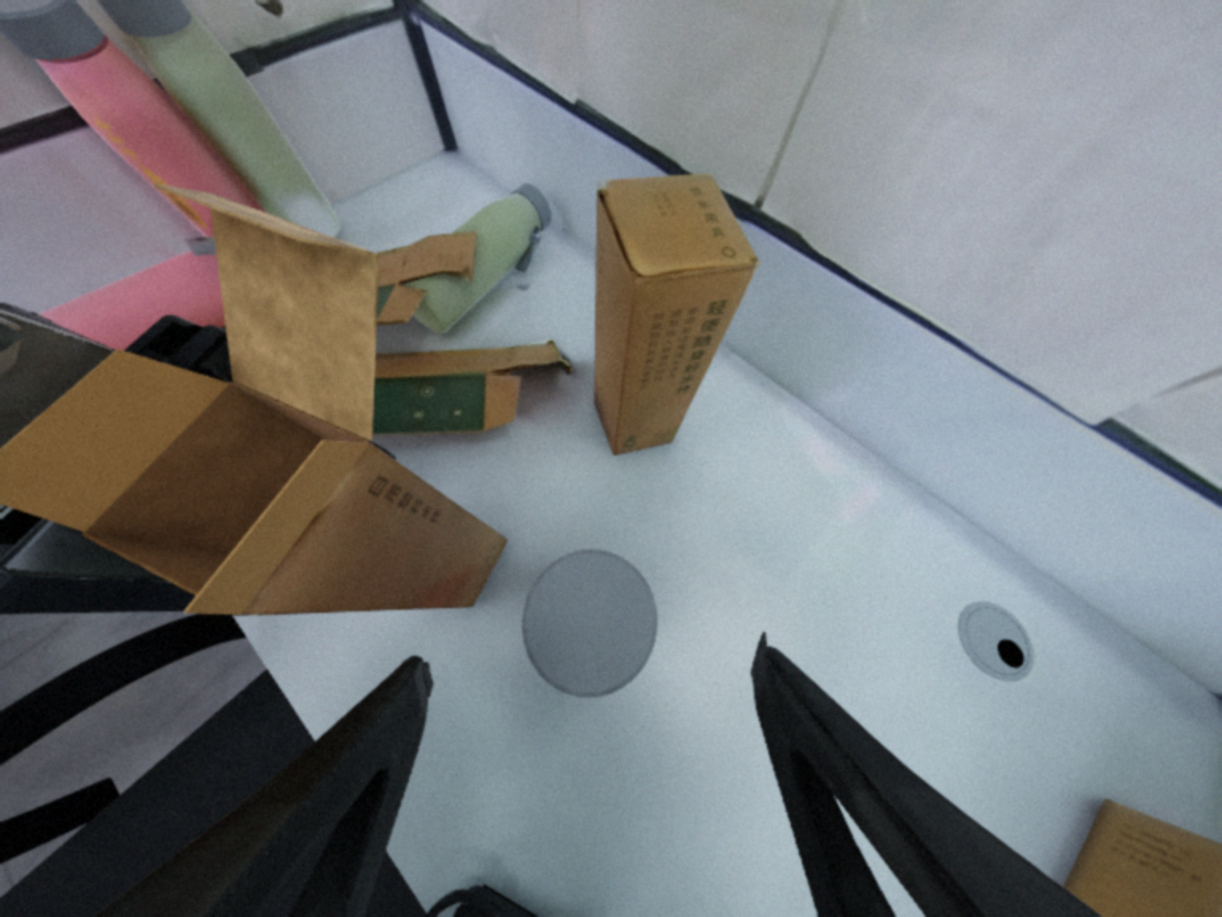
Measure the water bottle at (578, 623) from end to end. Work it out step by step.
Physical size ≈ 4.3 cm
Endpoints: (521, 623), (657, 623)
Size in pixels = 657 - 521 = 136 px
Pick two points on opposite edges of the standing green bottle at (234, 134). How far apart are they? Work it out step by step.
Physical size ≈ 6.1 cm
Endpoints: (215, 150), (267, 108)
Size in pixels = sqrt((267 - 215)^2 + (150 - 108)^2) = 67 px
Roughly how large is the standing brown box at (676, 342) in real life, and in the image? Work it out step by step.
Physical size ≈ 19.0 cm
Endpoints: (675, 436), (678, 175)
Size in pixels = sqrt((678 - 675)^2 + (436 - 175)^2) = 261 px
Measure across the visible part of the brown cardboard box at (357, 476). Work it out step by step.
Physical size ≈ 20.7 cm
Endpoints: (151, 358), (499, 558)
Size in pixels = sqrt((499 - 151)^2 + (558 - 358)^2) = 401 px
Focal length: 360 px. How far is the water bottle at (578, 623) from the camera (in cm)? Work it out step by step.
Depth = focal length * physical size / size in pixels = 360 * 4.3 / 136 = 11.4 cm
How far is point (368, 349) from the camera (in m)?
0.111
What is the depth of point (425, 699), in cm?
8.7
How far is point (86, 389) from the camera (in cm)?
10.3
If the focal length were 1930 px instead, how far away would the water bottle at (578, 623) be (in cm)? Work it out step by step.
Depth = focal length * physical size / size in pixels = 1930 * 4.3 / 136 = 61.0 cm
